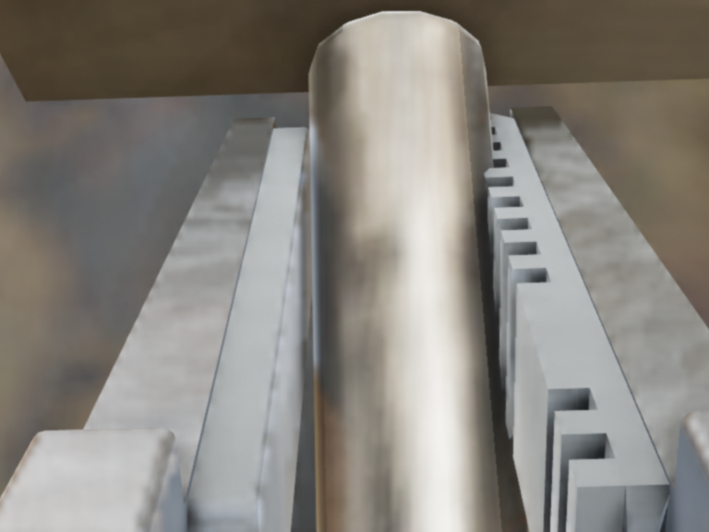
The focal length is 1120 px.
The camera is separated from pixel (x=467, y=163) by 3in.
The estimated depth of pixel (x=335, y=268) from the camera is 3in.
The estimated depth of pixel (x=344, y=465) from the camera is 3in.
